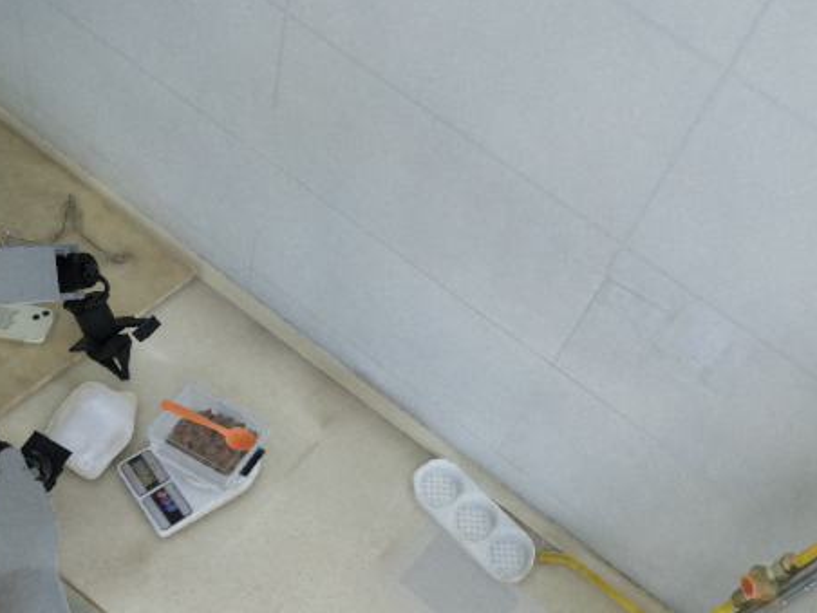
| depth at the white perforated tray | 1.63 metres |
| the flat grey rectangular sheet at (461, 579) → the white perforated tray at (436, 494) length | 0.17 metres |
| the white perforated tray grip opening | 0.10 metres |
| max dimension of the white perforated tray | 0.28 metres |
